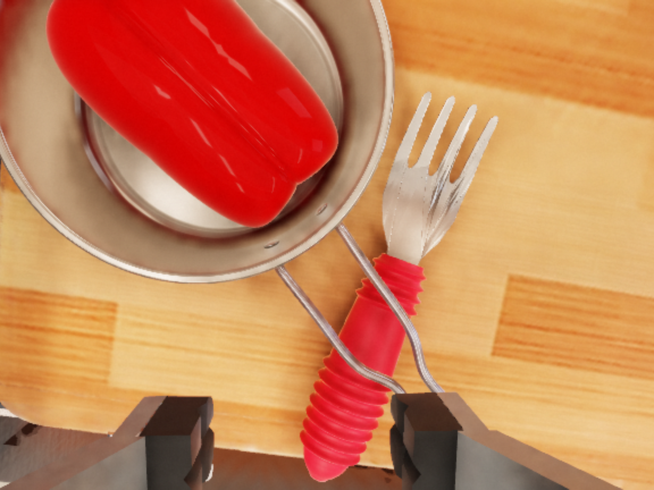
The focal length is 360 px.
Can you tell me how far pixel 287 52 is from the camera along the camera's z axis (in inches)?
4.66

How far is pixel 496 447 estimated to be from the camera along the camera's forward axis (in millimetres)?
64

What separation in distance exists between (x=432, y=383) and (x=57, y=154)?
12.6 centimetres

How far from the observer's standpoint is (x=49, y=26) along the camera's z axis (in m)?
0.077

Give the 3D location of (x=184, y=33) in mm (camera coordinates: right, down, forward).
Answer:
(-30, -44, 75)

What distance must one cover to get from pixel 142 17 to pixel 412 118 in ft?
0.269

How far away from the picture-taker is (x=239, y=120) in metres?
0.080

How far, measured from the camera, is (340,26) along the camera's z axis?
11.0cm

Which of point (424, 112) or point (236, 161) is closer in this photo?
point (236, 161)

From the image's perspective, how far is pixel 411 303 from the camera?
4.61 inches

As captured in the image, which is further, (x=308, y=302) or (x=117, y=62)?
(x=308, y=302)

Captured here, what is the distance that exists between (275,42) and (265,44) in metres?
0.039

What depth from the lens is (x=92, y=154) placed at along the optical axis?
0.379 ft

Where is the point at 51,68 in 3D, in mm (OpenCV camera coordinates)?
(-80, -51, 102)

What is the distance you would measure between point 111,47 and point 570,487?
113mm

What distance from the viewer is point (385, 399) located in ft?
0.397

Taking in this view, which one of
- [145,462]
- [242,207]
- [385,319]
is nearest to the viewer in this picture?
[145,462]
